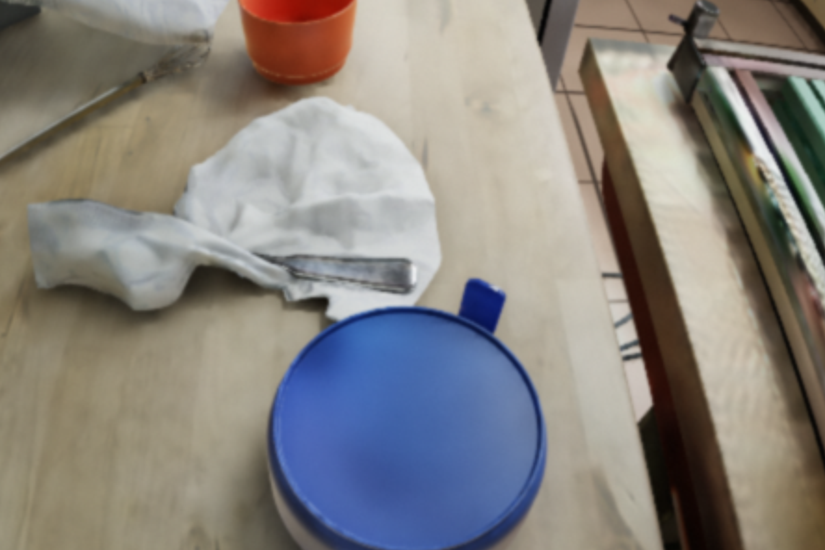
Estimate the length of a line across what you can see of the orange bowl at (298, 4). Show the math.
Real span: about 6.8 cm
Opposite edges: (241, 24), (354, 24)
Apparent span = 354 - 241 = 113 px
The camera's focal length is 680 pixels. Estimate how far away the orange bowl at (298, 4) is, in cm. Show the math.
Depth = focal length * real span / apparent span = 680 * 6.8 / 113 = 40.9 cm
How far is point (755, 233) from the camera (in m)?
0.414
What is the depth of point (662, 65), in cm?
55.9
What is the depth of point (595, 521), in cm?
25.0
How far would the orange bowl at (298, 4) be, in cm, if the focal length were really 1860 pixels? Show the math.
Depth = focal length * real span / apparent span = 1860 * 6.8 / 113 = 111.9 cm
